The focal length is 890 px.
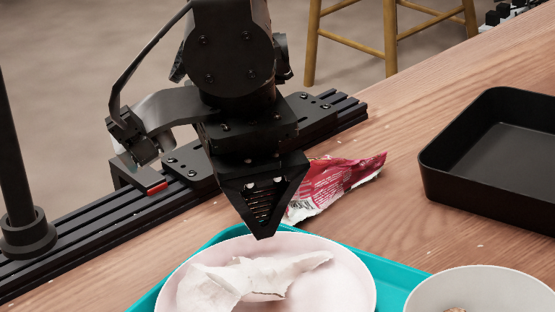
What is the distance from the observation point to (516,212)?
81.9 centimetres

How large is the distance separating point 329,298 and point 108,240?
237 millimetres

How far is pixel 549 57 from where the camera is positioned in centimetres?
112.5

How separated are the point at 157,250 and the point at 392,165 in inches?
10.46

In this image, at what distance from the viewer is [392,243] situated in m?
0.834

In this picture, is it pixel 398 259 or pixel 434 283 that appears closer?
pixel 434 283

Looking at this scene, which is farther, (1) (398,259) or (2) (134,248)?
(2) (134,248)

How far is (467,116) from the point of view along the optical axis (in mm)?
944

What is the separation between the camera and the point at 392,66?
2443 mm

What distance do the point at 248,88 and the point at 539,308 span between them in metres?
0.298

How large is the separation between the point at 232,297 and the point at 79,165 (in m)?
1.859

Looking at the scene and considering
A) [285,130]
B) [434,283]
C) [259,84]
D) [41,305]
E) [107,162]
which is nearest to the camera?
[259,84]

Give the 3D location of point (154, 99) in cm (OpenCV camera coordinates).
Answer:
(-9.4, -4.3, 68.0)

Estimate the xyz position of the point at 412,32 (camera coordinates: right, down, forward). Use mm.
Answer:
(375, -343, 2475)

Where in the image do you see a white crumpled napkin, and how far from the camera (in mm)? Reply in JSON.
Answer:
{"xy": [195, 286], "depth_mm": 748}

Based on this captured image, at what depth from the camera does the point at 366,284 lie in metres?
0.757

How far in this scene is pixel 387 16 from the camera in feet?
7.847

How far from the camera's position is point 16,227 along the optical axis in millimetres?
832
